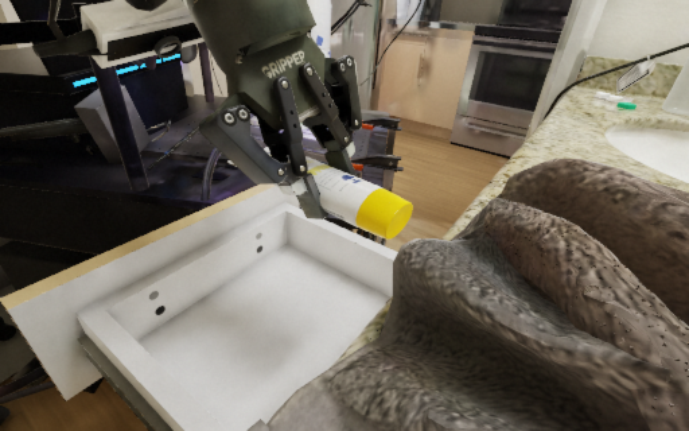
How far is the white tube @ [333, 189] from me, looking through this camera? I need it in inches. 10.2in
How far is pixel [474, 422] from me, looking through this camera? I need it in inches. 4.1in
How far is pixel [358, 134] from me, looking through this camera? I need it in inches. 31.8in
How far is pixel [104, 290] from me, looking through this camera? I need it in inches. 11.6in
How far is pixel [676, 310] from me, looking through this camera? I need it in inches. 4.7in
